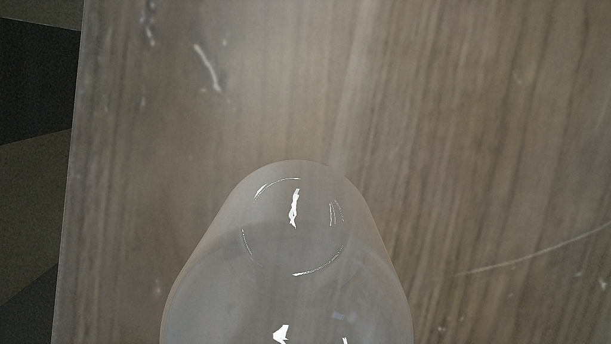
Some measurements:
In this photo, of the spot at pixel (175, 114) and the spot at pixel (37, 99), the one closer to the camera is the spot at pixel (175, 114).
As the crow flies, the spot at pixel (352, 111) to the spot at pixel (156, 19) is 8.7 cm.
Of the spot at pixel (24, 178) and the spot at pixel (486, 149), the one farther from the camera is the spot at pixel (24, 178).
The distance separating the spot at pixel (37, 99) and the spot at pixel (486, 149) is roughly 58.1 cm.
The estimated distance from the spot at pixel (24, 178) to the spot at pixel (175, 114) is 107.9 cm.
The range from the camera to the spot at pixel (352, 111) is 19.9 cm.
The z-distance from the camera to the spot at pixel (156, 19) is 19.3 cm.
